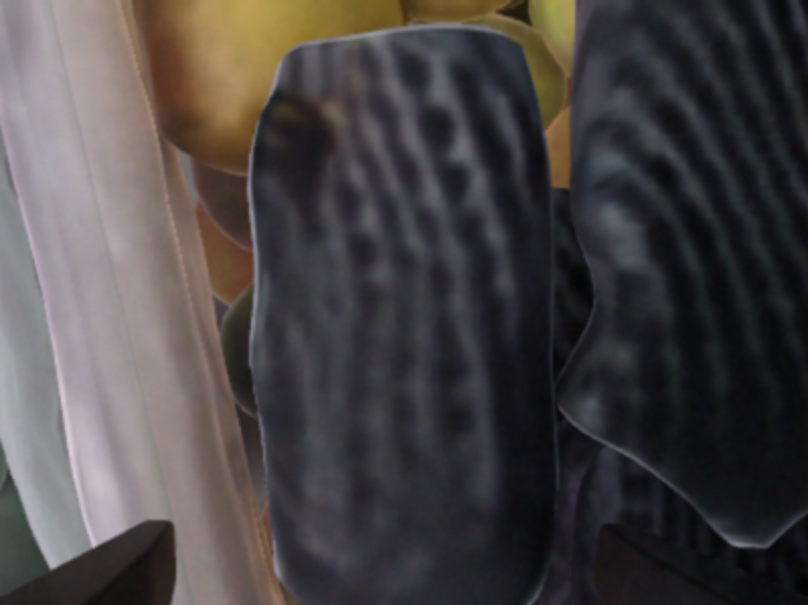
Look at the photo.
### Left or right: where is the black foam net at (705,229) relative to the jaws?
Right

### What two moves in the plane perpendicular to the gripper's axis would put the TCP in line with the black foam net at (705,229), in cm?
5cm right, then 5cm up

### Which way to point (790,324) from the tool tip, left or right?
Right

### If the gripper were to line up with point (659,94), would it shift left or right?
Right

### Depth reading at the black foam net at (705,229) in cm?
About 11cm

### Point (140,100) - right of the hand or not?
No

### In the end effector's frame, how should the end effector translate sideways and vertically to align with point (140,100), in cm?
4cm left, then 7cm up

